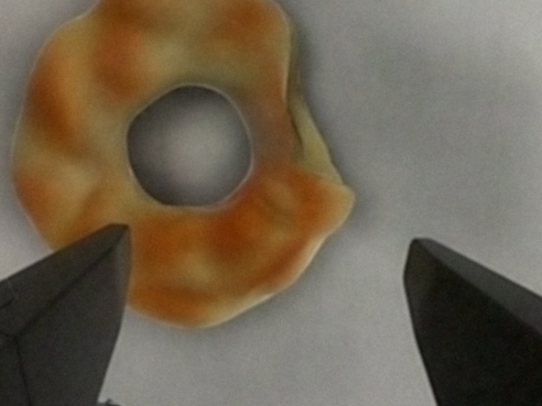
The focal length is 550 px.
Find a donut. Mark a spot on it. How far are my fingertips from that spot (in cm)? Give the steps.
Where the fingertips would meet: pixel (271, 256), depth ≈ 11.1 cm
Donut: pixel (271, 236), depth ≈ 14.8 cm
Forward = object depth − fingertip depth = 14.8 − 11.1 = 3.7 cm
Right of the fingertips ≈ 0.2 cm
Down from the fingertips ≈ -0.2 cm
Total distance = √(forward² + right² + down²) = √(3.7² + 0.2² + (-0.2)²) = 3.7 cm
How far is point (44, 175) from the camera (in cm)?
14.5
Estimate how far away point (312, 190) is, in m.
0.148
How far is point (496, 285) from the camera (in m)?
0.082
